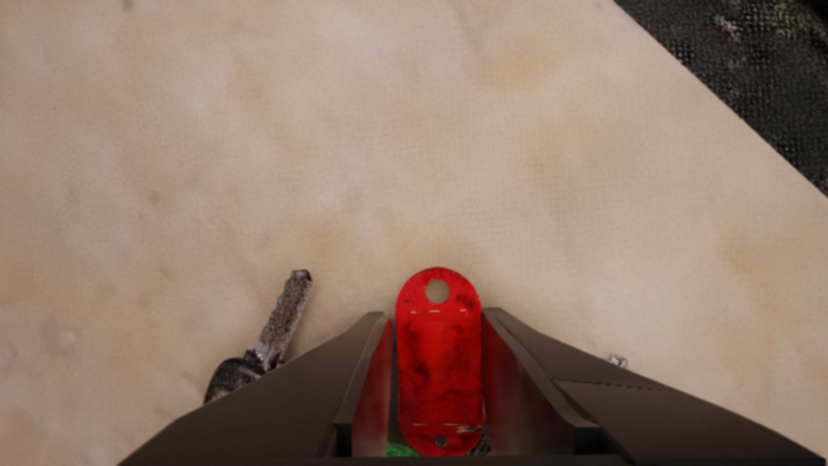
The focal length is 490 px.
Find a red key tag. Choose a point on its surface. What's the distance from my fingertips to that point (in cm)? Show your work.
Where the fingertips would meet: at (436, 364), depth: about 13.2 cm
Red key tag: at (454, 355), depth: about 12.6 cm
Forward = object depth - fingertip depth = 12.6 - 13.2 = -0.6 cm
Right of the fingertips: about 0.4 cm
Down from the fingertips: about -0.4 cm
Distance = sqrt(forward^2 + right^2 + down^2) = sqrt((-0.6)^2 + 0.4^2 + (-0.4)^2) = 0.8 cm
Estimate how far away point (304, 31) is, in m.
0.129
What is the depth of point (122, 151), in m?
0.131
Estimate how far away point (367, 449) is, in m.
0.076
